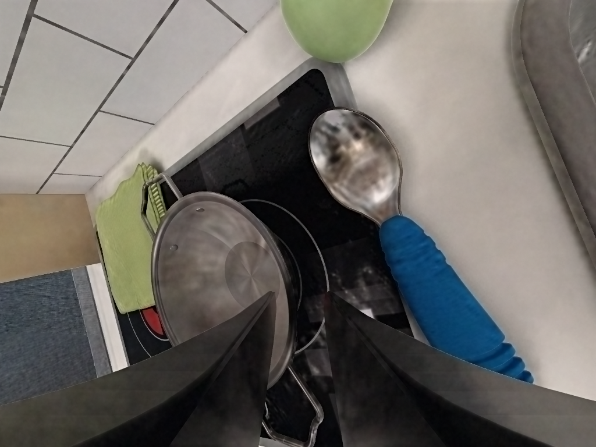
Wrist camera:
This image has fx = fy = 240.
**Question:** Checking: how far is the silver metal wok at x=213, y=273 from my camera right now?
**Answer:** It's roughly 0.150m from the lens.

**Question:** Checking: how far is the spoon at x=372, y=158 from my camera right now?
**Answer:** It's roughly 0.098m from the lens.

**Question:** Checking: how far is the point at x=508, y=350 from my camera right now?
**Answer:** It's roughly 0.076m from the lens.

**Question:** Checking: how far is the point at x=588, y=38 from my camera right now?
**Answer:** It's roughly 0.107m from the lens.

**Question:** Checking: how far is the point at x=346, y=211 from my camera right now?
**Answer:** It's roughly 0.108m from the lens.

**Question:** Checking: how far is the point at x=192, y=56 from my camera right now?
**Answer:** It's roughly 0.134m from the lens.

